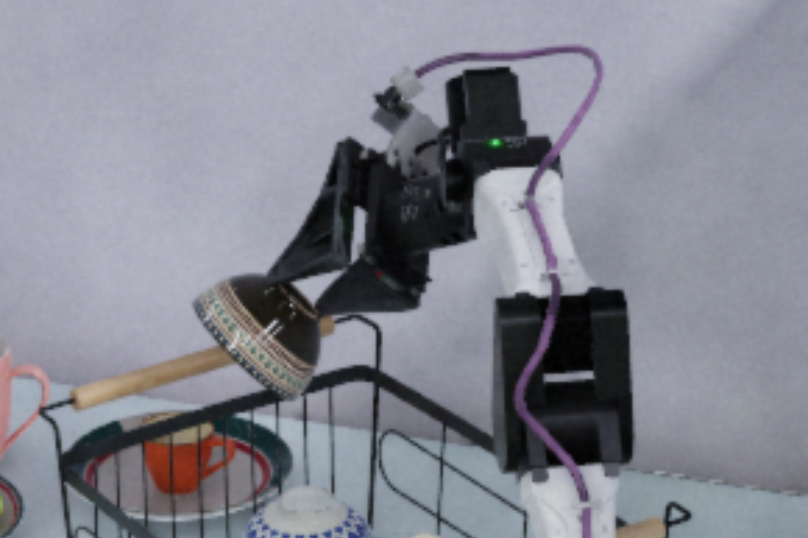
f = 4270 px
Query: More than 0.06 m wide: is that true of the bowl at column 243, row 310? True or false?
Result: True.
